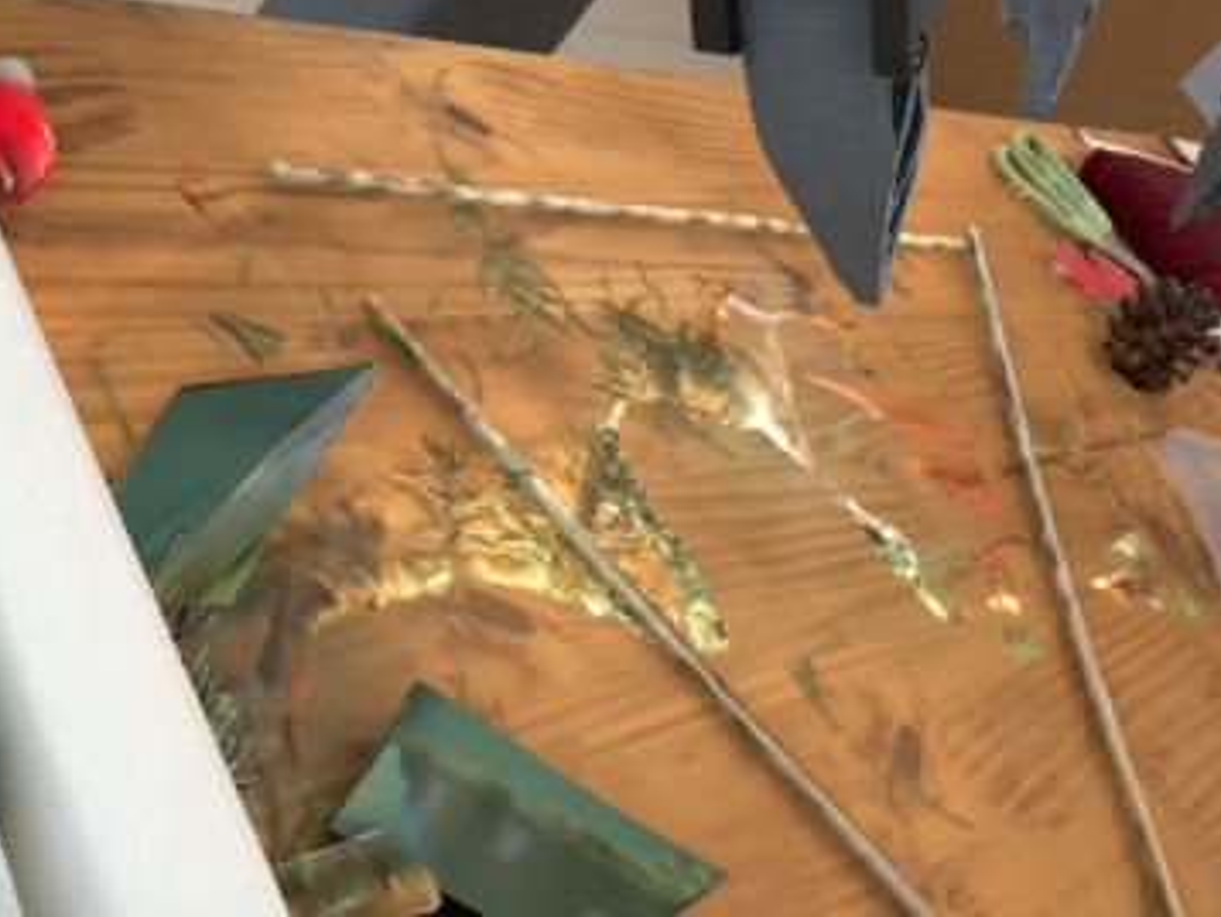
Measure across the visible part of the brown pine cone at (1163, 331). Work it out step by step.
Physical span: about 6.1 cm
Opposite edges: (1122, 374), (1206, 289)
Span in pixels = sqrt((1206 - 1122)^2 + (374 - 289)^2) = 120 px
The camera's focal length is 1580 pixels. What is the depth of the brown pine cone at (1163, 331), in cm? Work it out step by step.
Depth = focal length * physical span / span in pixels = 1580 * 6.1 / 120 = 80.3 cm
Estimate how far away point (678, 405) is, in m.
0.554
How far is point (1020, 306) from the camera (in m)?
0.792
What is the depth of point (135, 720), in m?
0.140
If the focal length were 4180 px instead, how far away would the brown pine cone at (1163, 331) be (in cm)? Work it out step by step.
Depth = focal length * physical span / span in pixels = 4180 * 6.1 / 120 = 212.5 cm
